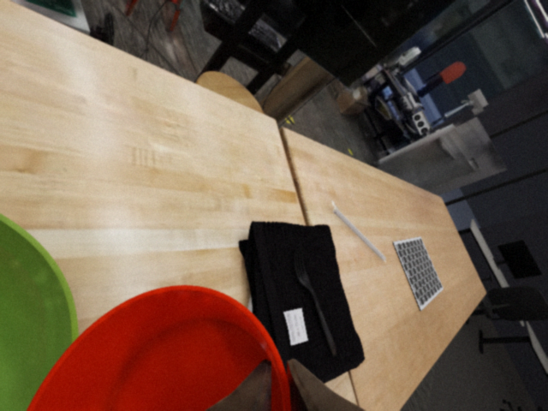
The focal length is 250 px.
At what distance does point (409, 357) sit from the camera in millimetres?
571

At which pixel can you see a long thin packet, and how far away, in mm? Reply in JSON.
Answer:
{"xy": [336, 211], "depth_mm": 574}

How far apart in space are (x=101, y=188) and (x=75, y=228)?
1.90 inches

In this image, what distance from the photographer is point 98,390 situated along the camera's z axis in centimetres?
9.1

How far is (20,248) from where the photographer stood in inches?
6.10

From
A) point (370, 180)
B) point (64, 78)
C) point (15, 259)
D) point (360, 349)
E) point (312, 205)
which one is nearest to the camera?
point (15, 259)

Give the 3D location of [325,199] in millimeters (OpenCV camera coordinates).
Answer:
(120, -13, 588)

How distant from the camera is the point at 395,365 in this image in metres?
0.519

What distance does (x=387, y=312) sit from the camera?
1.904ft

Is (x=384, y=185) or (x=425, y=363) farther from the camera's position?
(x=384, y=185)

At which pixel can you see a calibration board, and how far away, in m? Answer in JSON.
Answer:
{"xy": [419, 282], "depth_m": 0.781}

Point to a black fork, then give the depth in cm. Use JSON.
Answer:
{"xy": [303, 282], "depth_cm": 36.9}

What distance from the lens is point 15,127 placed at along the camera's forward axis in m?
0.235

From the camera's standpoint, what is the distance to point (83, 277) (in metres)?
0.227

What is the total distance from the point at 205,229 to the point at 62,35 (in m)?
0.284

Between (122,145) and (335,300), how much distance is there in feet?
1.189

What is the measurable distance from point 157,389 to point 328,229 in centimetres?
37.1

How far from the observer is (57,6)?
1.107m

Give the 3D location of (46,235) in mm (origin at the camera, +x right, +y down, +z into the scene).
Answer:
(-197, 26, 220)
